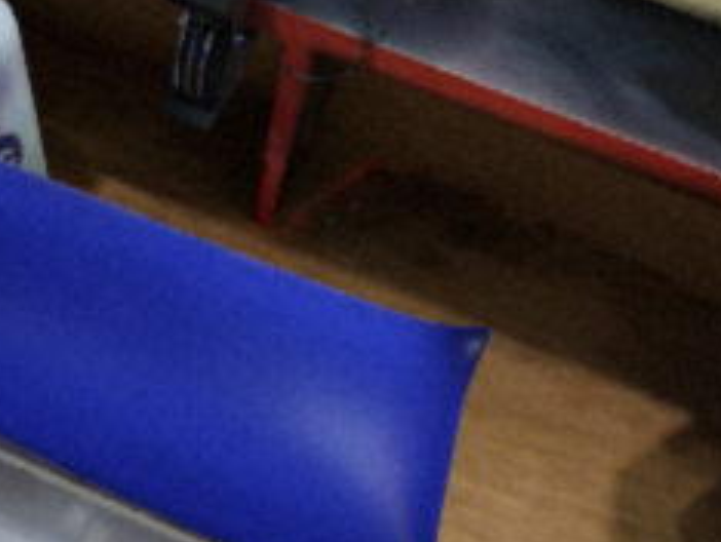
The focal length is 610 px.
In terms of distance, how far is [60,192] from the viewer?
0.219 meters

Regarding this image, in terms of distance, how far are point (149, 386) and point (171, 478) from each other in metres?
0.029

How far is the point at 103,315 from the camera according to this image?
18.7cm

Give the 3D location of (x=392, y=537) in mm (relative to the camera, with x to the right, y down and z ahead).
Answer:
(9, 81, 182)

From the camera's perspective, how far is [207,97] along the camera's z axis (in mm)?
304

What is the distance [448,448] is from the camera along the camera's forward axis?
0.682 feet

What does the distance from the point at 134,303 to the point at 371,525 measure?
0.103 m

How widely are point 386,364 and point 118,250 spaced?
100 mm

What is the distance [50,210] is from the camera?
0.208 m

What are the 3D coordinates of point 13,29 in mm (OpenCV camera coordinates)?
(-168, -116, 283)

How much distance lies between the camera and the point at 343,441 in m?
0.188

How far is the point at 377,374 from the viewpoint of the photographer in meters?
0.206

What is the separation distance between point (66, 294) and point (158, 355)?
0.038m

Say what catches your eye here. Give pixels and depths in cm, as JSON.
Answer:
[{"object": "blue cushion stand", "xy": [251, 374], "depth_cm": 19.0}]

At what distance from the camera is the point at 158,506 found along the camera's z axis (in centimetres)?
17.4
